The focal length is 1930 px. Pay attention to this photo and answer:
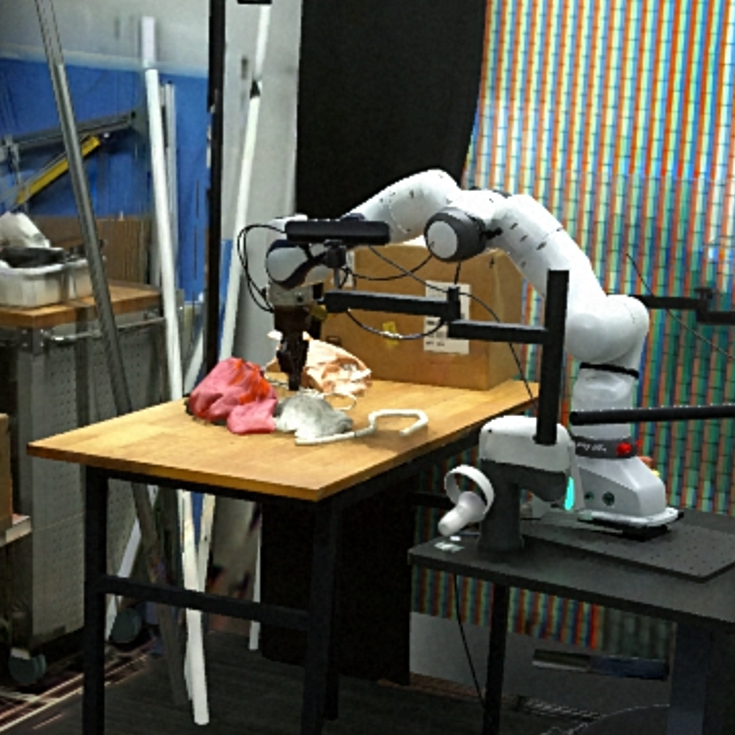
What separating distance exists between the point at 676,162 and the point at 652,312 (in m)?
0.349

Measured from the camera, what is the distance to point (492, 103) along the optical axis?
462.3 cm

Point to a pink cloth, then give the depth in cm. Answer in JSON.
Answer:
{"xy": [242, 402], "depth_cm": 376.7}

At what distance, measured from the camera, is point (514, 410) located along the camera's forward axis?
4.103 metres

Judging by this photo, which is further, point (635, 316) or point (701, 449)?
point (701, 449)

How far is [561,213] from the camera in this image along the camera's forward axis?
14.985ft

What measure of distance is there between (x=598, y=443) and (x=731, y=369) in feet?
3.439

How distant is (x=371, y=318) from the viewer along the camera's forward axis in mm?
4296

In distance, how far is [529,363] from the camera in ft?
15.254

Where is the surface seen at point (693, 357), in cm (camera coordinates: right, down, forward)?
(75.6, -2.5, 445.1)

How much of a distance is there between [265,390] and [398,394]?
49.3 centimetres

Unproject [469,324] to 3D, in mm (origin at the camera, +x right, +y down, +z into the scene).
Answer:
(160, -67, 3022)

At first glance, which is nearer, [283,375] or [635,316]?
[635,316]

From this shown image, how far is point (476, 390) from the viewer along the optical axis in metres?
4.244

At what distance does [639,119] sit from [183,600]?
1.649 metres

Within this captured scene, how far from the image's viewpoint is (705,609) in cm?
310.9

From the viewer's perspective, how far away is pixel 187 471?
3393 millimetres

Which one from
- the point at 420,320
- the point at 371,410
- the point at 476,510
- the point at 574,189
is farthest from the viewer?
the point at 574,189
